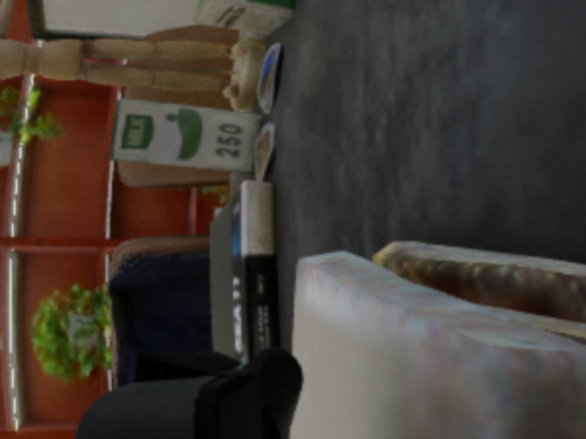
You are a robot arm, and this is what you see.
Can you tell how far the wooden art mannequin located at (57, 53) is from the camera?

about 448 mm

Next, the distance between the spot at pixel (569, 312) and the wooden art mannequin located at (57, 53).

about 477 mm

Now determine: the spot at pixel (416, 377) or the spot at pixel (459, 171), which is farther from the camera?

the spot at pixel (459, 171)

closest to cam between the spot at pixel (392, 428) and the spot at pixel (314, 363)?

the spot at pixel (392, 428)

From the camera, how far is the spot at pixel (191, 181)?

about 1063 mm

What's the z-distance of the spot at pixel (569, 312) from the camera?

about 115 mm

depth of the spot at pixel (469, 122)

about 193 mm

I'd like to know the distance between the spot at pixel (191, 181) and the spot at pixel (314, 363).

about 934 mm

